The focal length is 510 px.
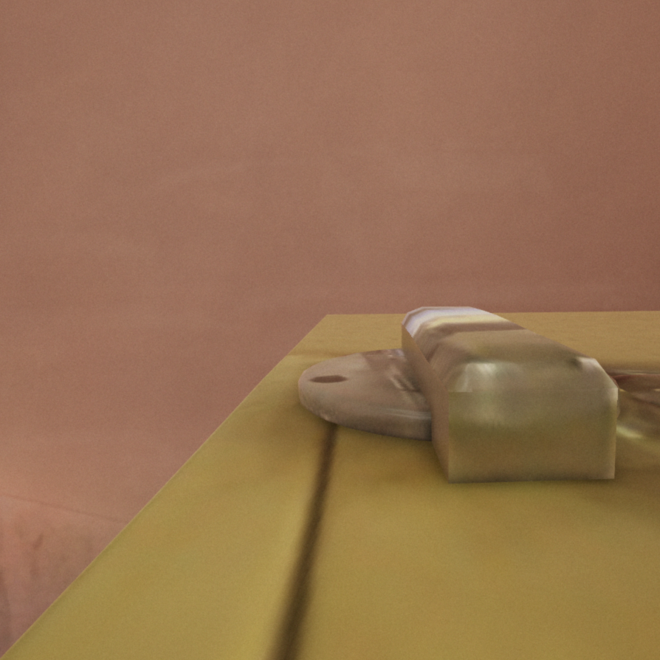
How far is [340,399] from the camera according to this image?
0.114 meters

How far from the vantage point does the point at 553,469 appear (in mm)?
81

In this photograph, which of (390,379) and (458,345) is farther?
(390,379)

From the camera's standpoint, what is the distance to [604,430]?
0.081 meters

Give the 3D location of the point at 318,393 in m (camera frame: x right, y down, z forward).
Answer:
(-0.003, 0.015, 0.121)

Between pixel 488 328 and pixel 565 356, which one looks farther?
pixel 488 328

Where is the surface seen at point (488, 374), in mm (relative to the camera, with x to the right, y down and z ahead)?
(25, 7, 80)

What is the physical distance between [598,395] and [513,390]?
1.4 cm

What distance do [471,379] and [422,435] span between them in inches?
1.02

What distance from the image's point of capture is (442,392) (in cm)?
8.6

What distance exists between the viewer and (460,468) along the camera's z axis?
81 mm

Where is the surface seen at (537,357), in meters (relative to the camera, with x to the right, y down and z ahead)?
(0.034, 0.005, 0.082)

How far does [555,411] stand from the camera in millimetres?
80

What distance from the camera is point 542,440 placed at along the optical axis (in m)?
0.081

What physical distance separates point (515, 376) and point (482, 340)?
0.043ft

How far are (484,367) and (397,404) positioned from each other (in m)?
0.029

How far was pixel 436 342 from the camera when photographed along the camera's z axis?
10.4 centimetres

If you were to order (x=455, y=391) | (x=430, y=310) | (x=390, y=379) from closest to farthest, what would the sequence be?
(x=455, y=391) < (x=390, y=379) < (x=430, y=310)

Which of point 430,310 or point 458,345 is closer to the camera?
point 458,345

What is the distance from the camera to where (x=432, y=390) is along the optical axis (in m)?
0.099

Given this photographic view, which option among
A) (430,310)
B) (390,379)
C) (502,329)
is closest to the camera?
(502,329)

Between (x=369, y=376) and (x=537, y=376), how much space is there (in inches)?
2.27
